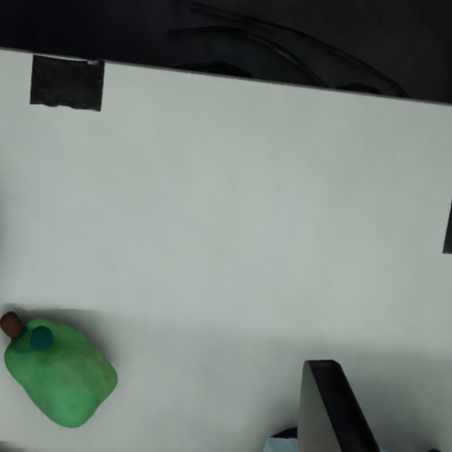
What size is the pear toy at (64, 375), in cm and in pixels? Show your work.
True size: about 9.5 cm
Endpoints: (7, 313), (96, 410)
Apparent size = sqrt((96 - 7)^2 + (410 - 313)^2) = 132 px
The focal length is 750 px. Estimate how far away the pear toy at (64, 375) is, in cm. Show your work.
Distance = focal length * true size / apparent size = 750 * 9.5 / 132 = 54.0 cm
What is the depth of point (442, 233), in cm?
58.0
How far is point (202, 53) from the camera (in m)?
1.314
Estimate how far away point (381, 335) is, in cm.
59.8
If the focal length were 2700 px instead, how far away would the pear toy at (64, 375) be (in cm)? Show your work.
Distance = focal length * true size / apparent size = 2700 * 9.5 / 132 = 194.3 cm
